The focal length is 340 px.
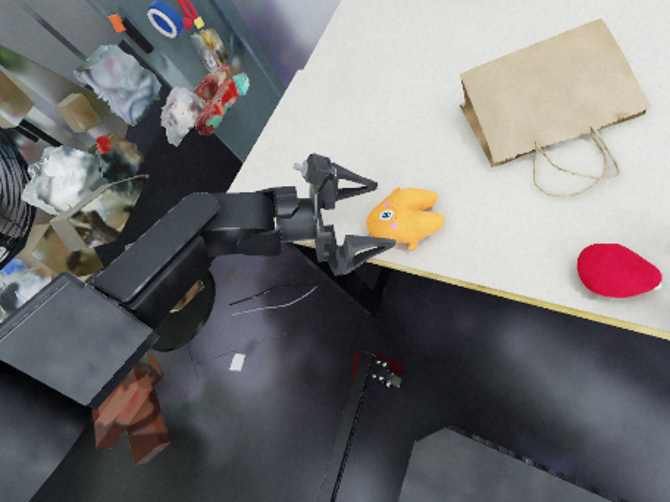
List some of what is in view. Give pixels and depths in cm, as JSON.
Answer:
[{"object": "orange plush toy", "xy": [401, 207], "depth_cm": 48.3}, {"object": "brown paper bag", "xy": [550, 72], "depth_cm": 46.7}, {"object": "red plush toy", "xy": [595, 273], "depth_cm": 36.7}]

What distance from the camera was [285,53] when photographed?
132.7 cm

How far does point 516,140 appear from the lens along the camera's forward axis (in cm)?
47.5

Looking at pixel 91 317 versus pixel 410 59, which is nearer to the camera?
pixel 91 317

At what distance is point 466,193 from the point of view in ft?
1.650

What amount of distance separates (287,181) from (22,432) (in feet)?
1.615

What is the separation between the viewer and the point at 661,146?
42.2 centimetres

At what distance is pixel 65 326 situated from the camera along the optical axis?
0.998 feet

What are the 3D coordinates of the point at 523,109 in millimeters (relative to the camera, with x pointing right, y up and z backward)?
(275, 207, -474)

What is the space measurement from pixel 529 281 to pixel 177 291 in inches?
16.61

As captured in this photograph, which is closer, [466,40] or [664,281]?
[664,281]

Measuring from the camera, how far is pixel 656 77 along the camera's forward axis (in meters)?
0.461

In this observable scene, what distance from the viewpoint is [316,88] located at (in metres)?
0.744

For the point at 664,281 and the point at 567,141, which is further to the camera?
the point at 567,141

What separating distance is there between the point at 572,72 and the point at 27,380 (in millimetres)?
710

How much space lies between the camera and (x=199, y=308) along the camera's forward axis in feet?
5.281

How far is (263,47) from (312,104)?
2.719 ft

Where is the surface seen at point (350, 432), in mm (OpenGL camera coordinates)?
(53, -537, -1045)
